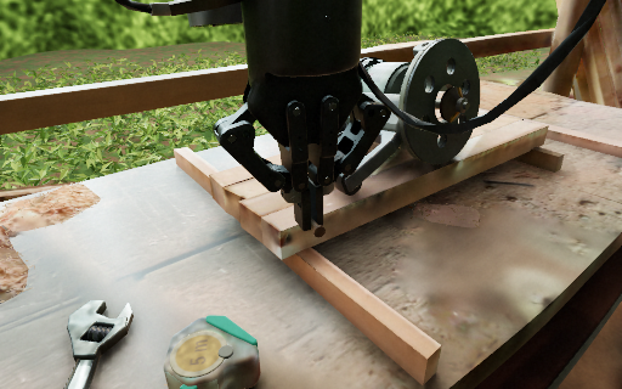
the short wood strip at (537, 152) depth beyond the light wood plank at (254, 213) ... 22 cm
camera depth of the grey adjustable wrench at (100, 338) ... 34 cm
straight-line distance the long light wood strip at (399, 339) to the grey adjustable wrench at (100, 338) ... 26 cm
